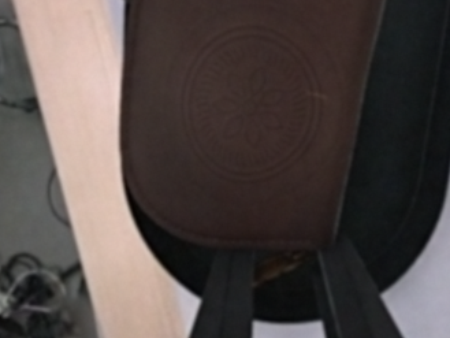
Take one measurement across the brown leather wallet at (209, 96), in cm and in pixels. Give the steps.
Real span ≈ 8.4 cm
Edges: (120, 78), (356, 128)
Apparent span = √((356 - 120)² + (128 - 78)²) = 241 px
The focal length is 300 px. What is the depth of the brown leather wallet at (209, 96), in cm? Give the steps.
Distance from the camera = focal length × real span / apparent span = 300 × 8.4 / 241 = 10.5 cm
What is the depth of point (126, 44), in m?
0.104
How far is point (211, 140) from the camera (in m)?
0.104
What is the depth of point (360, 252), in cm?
16.9
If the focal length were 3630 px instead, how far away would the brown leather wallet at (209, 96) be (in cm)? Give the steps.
Distance from the camera = focal length × real span / apparent span = 3630 × 8.4 / 241 = 126.5 cm
